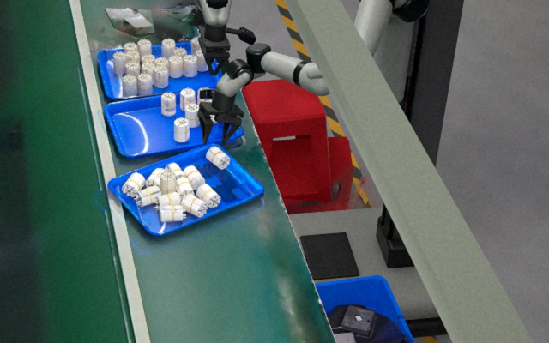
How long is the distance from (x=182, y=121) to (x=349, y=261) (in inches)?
30.76

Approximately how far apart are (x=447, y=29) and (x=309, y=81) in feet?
1.665

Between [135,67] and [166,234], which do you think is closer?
[166,234]

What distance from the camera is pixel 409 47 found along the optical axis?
9.781 ft

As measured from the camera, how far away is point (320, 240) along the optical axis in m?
3.559

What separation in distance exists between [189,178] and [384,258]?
34.26 inches

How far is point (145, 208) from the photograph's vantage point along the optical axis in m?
2.827

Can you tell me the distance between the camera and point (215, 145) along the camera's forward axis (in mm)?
3006

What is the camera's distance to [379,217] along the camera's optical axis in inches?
139.55

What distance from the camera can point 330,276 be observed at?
343.2 centimetres

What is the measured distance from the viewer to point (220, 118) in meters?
2.852

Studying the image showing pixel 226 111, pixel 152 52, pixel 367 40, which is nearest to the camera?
pixel 367 40

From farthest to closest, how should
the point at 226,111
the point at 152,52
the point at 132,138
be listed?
1. the point at 152,52
2. the point at 132,138
3. the point at 226,111

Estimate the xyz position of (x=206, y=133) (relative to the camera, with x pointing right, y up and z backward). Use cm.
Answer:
(-17.3, 9.7, -287.1)

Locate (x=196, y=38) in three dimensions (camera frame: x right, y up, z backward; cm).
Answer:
(-23.3, 39.7, -336.4)

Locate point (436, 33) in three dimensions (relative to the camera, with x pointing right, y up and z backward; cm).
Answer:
(42.9, 36.8, -300.1)

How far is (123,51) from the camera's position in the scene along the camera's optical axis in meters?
3.361

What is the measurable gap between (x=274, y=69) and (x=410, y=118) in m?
0.551

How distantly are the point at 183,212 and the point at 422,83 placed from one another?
771mm

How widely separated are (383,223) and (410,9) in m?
0.926

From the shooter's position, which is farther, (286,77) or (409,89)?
(409,89)

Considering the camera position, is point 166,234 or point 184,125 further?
point 184,125

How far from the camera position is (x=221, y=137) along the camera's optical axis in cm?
307.8
